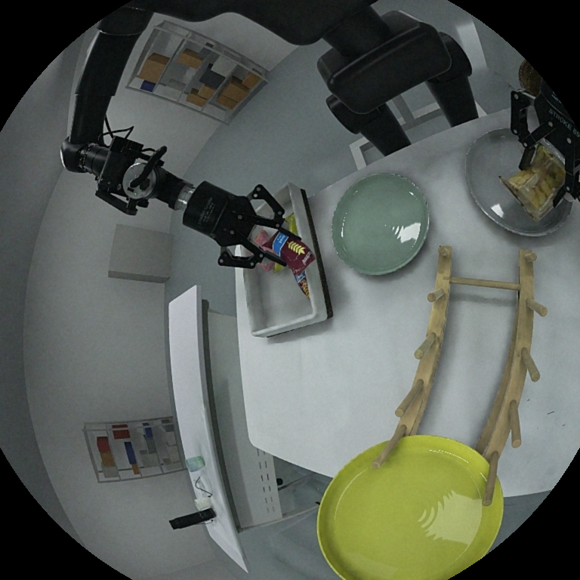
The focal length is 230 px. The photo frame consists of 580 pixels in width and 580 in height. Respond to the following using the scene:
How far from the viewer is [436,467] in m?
0.153

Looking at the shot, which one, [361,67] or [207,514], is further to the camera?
[207,514]

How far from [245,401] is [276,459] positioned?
4.477 feet

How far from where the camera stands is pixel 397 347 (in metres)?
0.319

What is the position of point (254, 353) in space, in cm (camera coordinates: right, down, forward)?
(-9.2, 16.4, 57.3)

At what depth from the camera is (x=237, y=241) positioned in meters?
0.323

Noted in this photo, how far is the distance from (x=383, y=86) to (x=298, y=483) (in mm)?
2101

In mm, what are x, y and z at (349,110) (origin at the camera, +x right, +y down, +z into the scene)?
(132, -399, 383)

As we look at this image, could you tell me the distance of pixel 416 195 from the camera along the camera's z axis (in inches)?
11.98

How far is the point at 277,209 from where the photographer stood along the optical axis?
1.039ft

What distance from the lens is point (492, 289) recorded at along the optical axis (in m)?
0.222

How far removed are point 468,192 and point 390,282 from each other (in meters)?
0.198

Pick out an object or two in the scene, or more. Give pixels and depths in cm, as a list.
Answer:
- light green plate (371, 242): 36.3 cm
- wooden plate rack (410, 409): 21.0 cm
- black cylinder (206, 515): 65.7 cm

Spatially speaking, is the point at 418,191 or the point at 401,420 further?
the point at 418,191

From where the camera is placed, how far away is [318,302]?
0.390m

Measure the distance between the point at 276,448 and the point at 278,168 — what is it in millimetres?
1947

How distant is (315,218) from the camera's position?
1.529 feet

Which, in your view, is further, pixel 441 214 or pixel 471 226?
pixel 441 214
